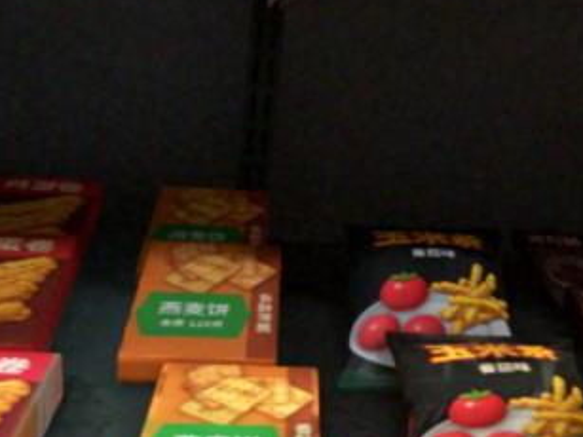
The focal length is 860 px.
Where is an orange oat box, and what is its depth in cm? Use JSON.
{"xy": [225, 295], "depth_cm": 59.4}
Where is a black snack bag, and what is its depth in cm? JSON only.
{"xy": [500, 434], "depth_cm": 45.4}
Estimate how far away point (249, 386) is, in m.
0.51
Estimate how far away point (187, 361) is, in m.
0.53
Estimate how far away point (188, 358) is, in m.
0.53
